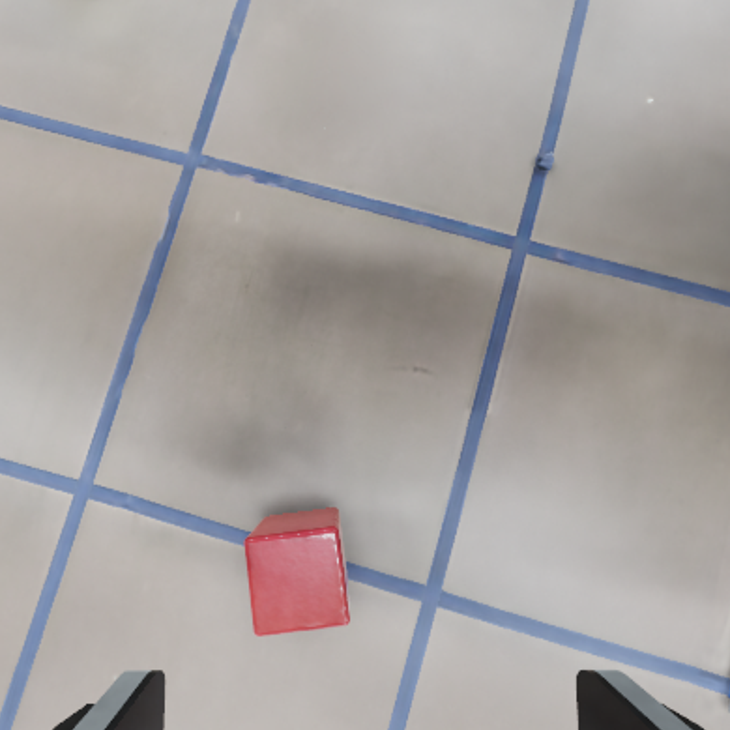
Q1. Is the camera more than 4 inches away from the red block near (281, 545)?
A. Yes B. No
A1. A.

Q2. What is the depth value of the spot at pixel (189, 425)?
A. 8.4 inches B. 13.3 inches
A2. A.

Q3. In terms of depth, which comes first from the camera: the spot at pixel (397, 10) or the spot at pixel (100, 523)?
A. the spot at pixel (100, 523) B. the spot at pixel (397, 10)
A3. A.

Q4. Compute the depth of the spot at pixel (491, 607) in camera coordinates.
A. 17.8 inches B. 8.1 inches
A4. B.

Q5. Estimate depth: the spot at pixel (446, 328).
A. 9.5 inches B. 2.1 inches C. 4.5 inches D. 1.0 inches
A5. A.

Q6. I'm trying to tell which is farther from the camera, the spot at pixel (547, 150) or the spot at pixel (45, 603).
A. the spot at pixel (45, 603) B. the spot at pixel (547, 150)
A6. B.

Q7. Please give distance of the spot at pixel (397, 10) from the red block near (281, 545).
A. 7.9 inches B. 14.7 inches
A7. B.

